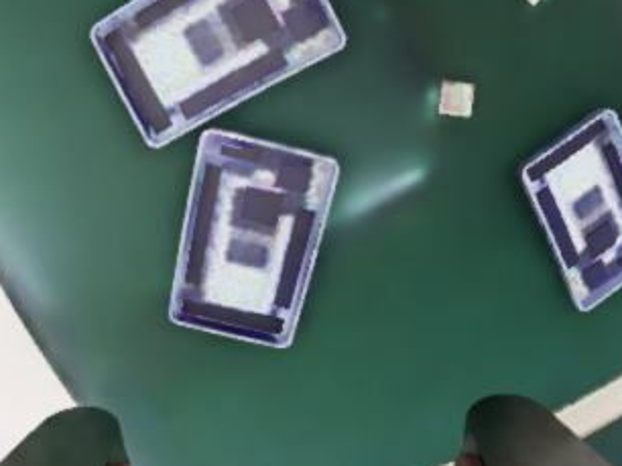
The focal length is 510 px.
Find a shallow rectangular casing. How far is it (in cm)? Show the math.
Position in the image: (222, 257)
Edges: (183, 222), (316, 254)
Span in the image = sqrt((316 - 183)**2 + (254 - 222)**2) = 137 px
Real span ~ 6.6 cm
Depth = focal length * real span / span in the image = 510 * 6.6 / 137 = 24.6 cm
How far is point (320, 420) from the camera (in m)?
0.278
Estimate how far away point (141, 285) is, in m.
0.253
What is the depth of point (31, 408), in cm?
26.8
